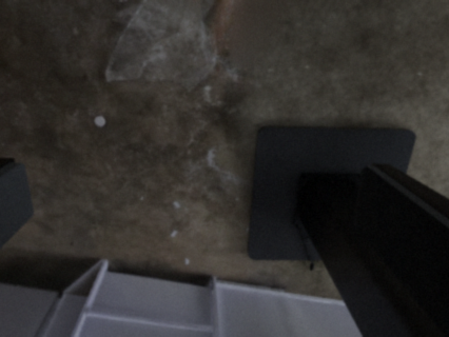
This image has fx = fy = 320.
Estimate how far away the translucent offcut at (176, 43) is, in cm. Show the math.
True size ≈ 26.2 cm
Opposite edges: (116, 43), (210, 43)
Apparent size = 210 − 116 = 94 px
Depth = focal length × true size / apparent size = 320 × 26.2 / 94 = 89.2 cm
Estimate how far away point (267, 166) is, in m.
1.010
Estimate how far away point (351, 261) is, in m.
0.704
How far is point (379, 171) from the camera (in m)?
0.072
